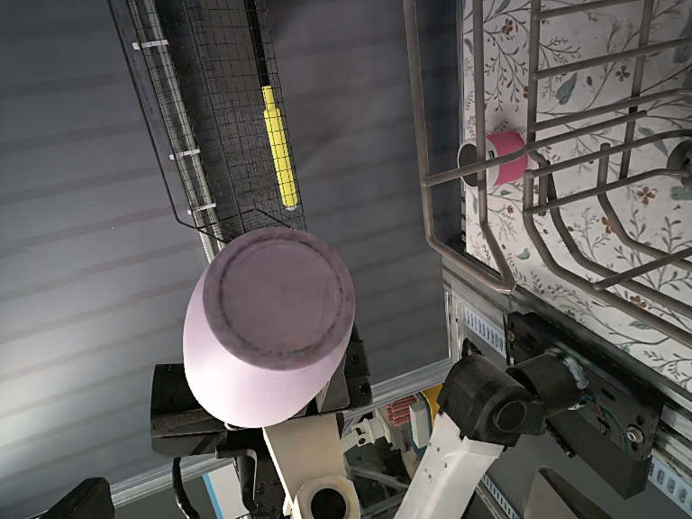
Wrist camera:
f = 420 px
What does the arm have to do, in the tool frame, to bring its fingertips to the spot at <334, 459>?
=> Go 0.5cm right, 14.9cm down and 12.8cm forward.
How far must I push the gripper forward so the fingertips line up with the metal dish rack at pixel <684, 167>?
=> Around 21.7cm to go.
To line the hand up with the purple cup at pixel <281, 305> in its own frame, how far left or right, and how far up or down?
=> You'd move 1.4cm left and 1.0cm up.
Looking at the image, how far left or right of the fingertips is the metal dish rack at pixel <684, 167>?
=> Probably 25.4cm right.
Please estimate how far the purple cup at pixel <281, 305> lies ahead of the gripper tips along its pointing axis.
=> Close to 6.3cm.
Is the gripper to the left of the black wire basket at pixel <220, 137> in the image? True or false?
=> false
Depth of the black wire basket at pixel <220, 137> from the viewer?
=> 39.9cm, roughly.
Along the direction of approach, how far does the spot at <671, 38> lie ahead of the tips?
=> I'd say 27.5cm.
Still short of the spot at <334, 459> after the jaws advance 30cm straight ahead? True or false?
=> false
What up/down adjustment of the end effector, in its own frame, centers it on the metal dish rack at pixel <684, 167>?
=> Go 1.7cm up.
